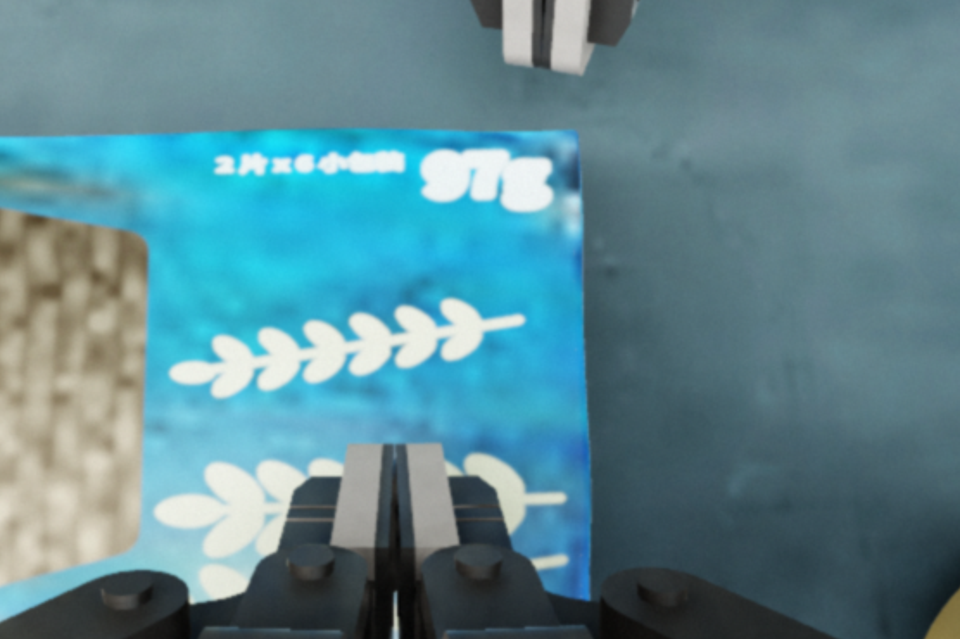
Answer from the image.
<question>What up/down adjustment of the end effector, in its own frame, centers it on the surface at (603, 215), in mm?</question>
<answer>Go 31 mm up.</answer>
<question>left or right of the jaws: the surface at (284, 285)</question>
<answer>Left for the surface at (284, 285).</answer>
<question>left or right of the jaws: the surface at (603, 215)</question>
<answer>Right for the surface at (603, 215).</answer>
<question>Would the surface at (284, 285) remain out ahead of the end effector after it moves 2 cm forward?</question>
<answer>yes</answer>
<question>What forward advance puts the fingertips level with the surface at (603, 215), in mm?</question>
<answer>About 92 mm along the axis.</answer>
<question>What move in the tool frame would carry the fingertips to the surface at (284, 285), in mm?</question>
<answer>Go 18 mm left, 27 mm up and 35 mm forward.</answer>
